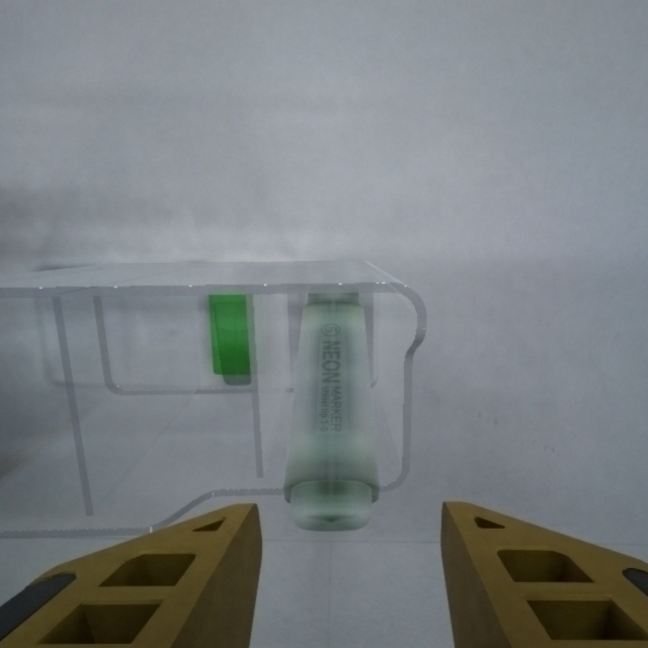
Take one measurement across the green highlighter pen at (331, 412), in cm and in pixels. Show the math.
Physical size ~ 2.4 cm
Opposite edges: (291, 412), (372, 412)
Size in pixels = 372 - 291 = 81 px
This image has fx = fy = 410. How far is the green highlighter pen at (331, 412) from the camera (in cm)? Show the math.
Depth = focal length * physical size / size in pixels = 410 * 2.4 / 81 = 12.1 cm
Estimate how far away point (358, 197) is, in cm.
18.4
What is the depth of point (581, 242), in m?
0.190
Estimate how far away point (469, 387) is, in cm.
20.4
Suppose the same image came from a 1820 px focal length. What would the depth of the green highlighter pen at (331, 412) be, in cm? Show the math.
Depth = focal length * physical size / size in pixels = 1820 * 2.4 / 81 = 53.9 cm
